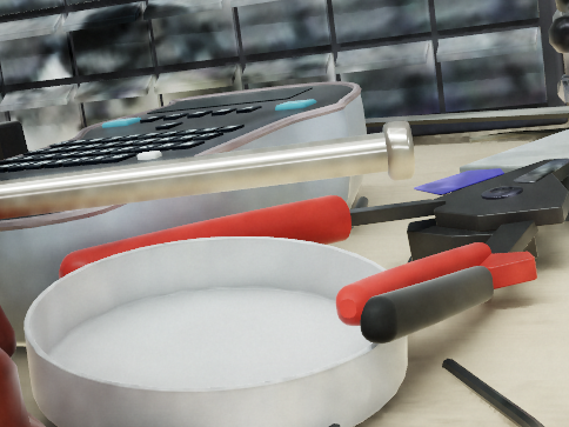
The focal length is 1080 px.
Is the crimping pliers seen at [484, 206] out past 20 cm from the camera? Answer yes or no.
yes
Figure out whether the spot at pixel [48, 177] or the spot at pixel [491, 345] is nearer the camera.
the spot at pixel [48, 177]
Is the camera more than 8.3 cm away from the spot at pixel [28, 205]? Answer yes or no.
yes
What is the Euclidean distance between the spot at pixel [45, 387] and the spot at pixel [406, 412]?
approximately 7 cm
How far is the spot at pixel [406, 412] from where the picture was taken?
approximately 21 cm
